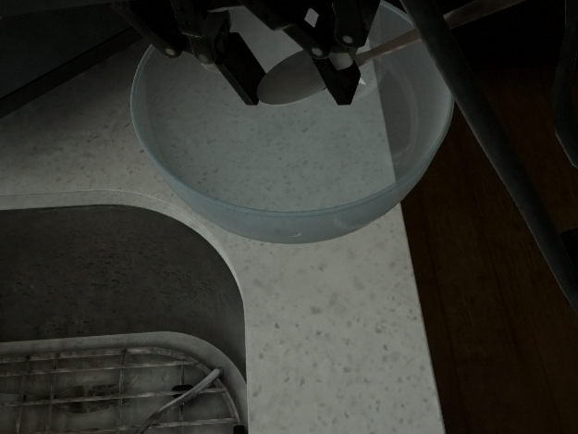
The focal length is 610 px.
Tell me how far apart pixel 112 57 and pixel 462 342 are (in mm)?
1033

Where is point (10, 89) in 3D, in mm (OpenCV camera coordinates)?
(-165, -76, 365)

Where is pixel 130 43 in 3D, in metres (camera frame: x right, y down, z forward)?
(-0.103, -0.113, 0.399)

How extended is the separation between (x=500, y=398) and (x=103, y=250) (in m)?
1.002

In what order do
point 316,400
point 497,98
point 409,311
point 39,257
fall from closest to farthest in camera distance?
point 316,400, point 409,311, point 39,257, point 497,98

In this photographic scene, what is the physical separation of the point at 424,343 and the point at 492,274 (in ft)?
3.631

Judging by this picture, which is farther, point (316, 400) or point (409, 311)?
point (409, 311)

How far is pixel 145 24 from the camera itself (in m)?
0.307

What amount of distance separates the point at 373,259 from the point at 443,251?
1.089 metres

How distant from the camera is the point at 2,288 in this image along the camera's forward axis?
0.495 meters

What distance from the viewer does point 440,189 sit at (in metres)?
1.501

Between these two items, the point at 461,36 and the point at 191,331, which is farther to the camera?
the point at 461,36

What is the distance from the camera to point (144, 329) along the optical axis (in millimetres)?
563

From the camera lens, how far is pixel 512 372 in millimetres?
1244

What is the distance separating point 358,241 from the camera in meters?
0.369

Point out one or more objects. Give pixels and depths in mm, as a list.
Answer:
- spoon (461,16): 311 mm

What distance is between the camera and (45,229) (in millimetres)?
431

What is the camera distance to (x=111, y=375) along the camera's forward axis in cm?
56.7
